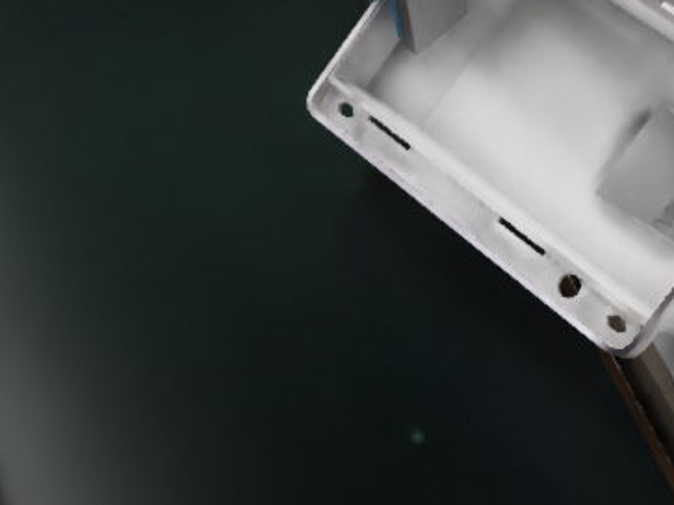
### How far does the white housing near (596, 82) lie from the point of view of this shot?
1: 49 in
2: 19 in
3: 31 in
2

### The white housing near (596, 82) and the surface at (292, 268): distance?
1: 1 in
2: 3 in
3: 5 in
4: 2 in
3

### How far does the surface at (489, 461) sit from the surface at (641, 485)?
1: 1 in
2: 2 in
2

